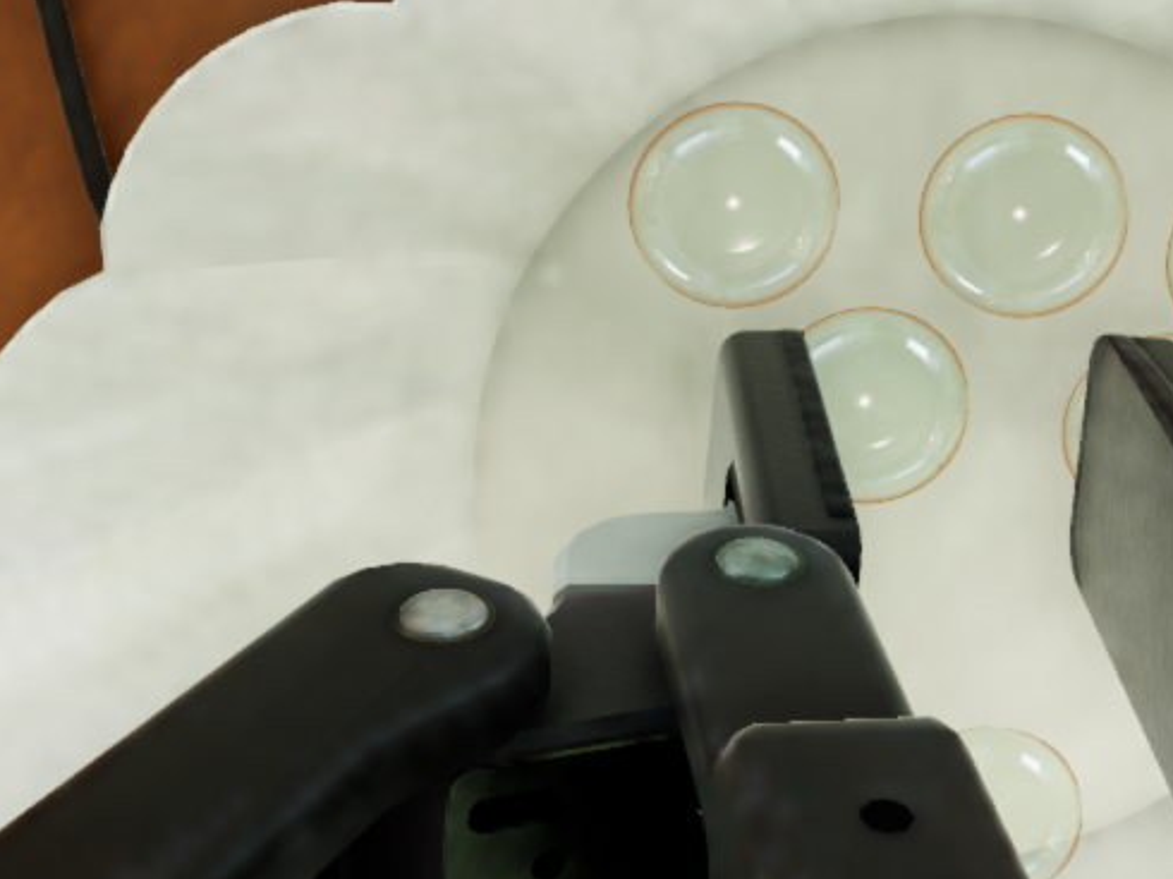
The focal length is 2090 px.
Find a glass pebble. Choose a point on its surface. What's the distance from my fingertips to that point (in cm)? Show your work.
Where the fingertips would meet: at (936, 434), depth ≈ 16.8 cm
Glass pebble: at (1023, 214), depth ≈ 17.2 cm
Forward = object depth − fingertip depth = 17.2 − 16.8 = 0.4 cm
Right of the fingertips ≈ 0.8 cm
Down from the fingertips ≈ -1.8 cm
Distance = √(forward² + right² + down²) = √(0.4² + 0.8² + (-1.8)²) = 2.0 cm
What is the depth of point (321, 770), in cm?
10.1
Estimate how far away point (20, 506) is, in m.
0.14
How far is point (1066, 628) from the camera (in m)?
0.19
